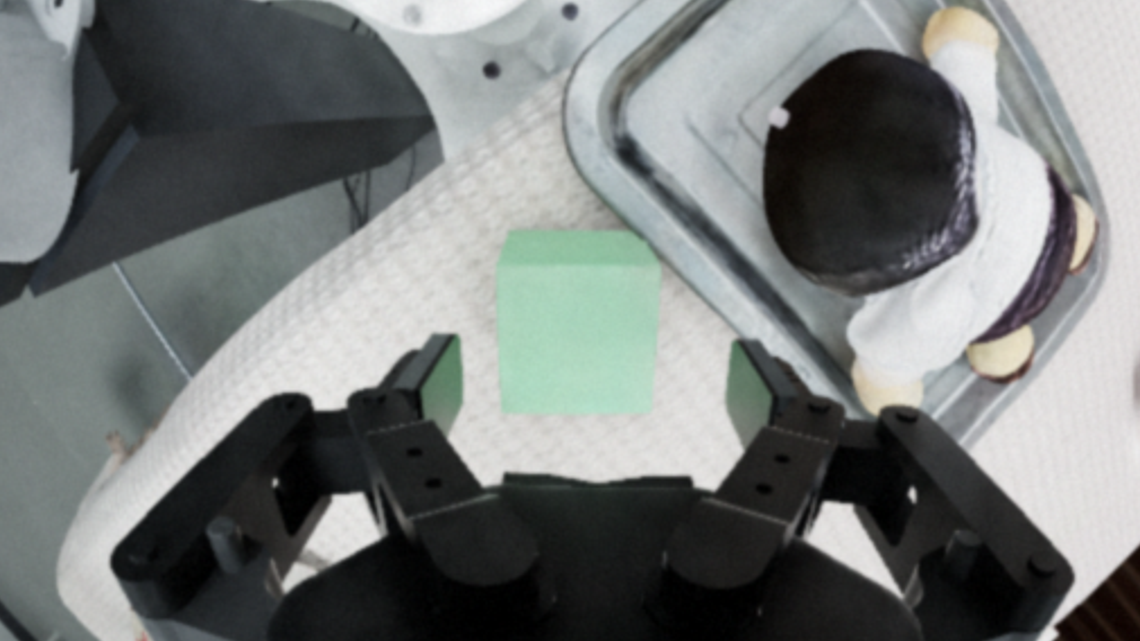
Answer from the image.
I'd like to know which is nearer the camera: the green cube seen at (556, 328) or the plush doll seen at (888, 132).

plush doll

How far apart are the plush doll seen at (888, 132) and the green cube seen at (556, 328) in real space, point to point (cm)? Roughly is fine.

11

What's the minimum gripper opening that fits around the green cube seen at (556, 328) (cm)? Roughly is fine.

5

